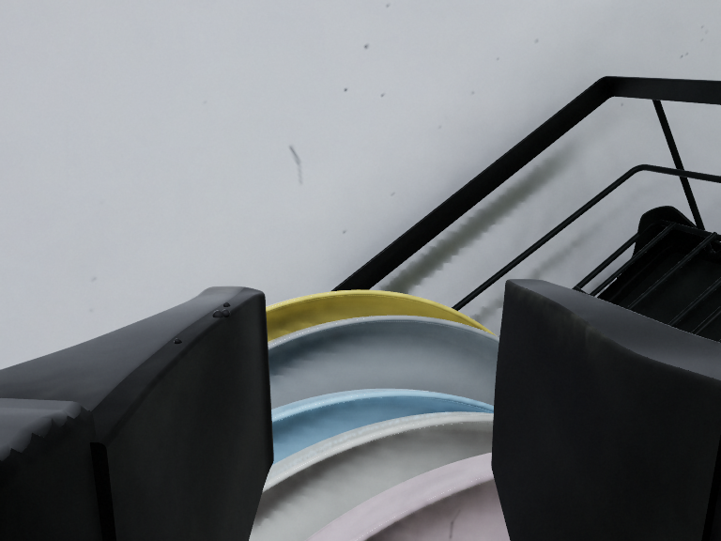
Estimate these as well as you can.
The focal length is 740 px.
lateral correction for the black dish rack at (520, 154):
Right
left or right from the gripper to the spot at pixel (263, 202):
Left
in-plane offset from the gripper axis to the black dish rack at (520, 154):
Right 83 millimeters, down 22 millimeters
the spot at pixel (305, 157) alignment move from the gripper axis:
Left 30 millimeters, down 22 millimeters
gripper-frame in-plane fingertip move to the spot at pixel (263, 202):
Left 51 millimeters, down 44 millimeters
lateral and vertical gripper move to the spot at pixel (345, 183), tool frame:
Left 9 millimeters, down 38 millimeters
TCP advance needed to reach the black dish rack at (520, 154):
313 millimeters
